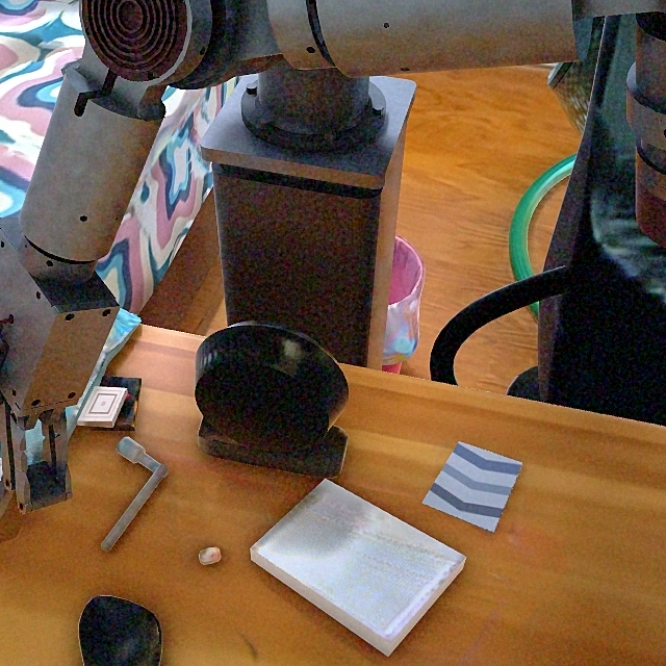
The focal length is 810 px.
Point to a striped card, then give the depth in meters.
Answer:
(469,488), 0.610 meters

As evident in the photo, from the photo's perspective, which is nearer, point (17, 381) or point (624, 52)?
point (17, 381)

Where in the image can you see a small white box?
(101, 412)

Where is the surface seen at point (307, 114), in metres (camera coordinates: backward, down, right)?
(-0.706, -0.190, -0.022)

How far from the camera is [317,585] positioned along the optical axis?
53.4 cm

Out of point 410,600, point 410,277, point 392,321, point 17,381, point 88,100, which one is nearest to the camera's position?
point 88,100

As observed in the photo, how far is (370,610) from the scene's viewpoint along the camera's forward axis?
1.711ft

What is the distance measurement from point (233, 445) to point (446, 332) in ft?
0.954

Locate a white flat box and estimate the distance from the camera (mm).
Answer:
[361,563], 547 mm

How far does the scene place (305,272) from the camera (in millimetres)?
796

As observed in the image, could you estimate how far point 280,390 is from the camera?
0.538m

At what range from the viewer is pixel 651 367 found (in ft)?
3.088

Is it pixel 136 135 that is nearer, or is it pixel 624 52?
pixel 136 135

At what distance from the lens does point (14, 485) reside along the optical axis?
19.24 inches

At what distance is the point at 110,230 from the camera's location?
1.410 feet

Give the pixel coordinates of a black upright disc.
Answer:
(278, 414)

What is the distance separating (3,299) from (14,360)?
0.035 metres

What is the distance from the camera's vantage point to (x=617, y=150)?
0.771 m

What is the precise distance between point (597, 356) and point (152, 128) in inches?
26.37

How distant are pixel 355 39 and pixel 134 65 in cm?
10.5

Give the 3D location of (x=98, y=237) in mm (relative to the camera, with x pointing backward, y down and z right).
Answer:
(-426, -50, -123)
